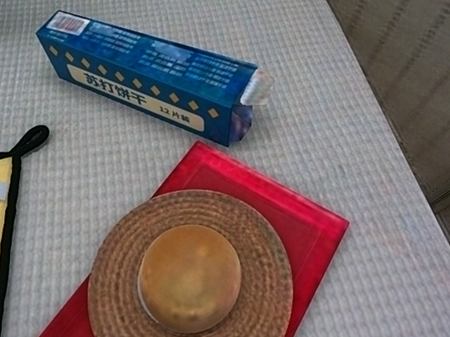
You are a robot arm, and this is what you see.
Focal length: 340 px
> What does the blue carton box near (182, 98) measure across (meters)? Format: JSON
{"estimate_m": 0.075}
